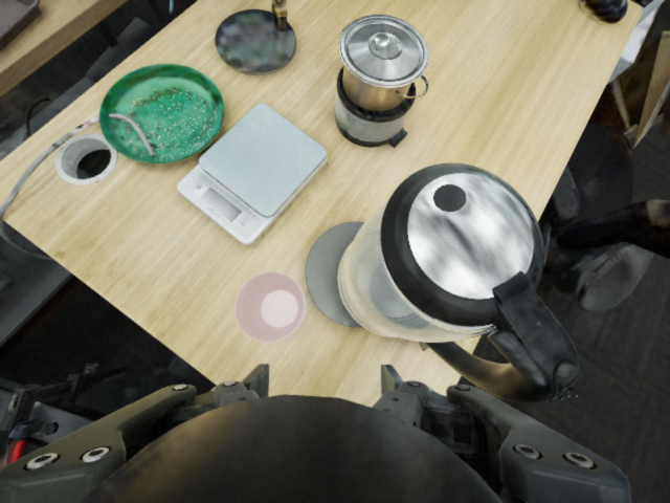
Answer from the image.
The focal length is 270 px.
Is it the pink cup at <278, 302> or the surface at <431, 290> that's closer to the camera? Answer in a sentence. Of the two, the pink cup at <278, 302> and the surface at <431, 290>, the one nearest the camera is the surface at <431, 290>.
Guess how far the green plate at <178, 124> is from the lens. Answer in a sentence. The estimated depth of the green plate at <178, 124> from the camera is 446mm.
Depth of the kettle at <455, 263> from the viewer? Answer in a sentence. The range from the camera to the kettle at <455, 263> is 176mm.
